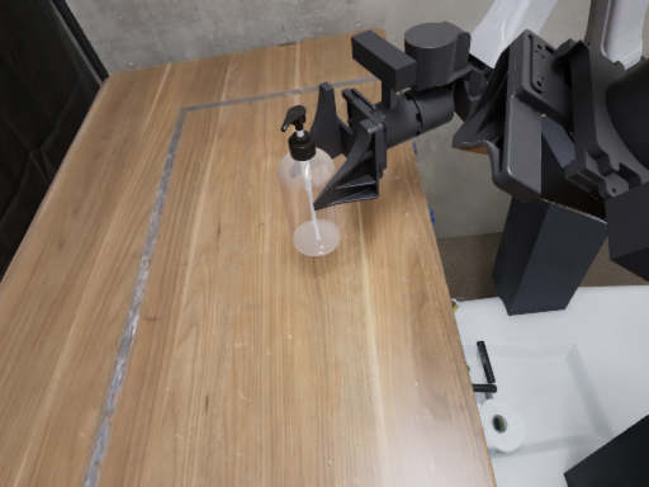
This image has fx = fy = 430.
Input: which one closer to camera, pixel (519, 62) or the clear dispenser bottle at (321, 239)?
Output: pixel (519, 62)
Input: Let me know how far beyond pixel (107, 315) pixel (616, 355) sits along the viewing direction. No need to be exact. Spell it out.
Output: thirty-three centimetres
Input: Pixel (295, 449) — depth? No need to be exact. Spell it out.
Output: fifty-one centimetres
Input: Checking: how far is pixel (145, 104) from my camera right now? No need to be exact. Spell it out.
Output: one hundred three centimetres
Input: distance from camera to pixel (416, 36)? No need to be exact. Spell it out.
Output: forty-seven centimetres
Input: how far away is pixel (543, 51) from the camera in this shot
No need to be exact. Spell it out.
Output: twenty-three centimetres
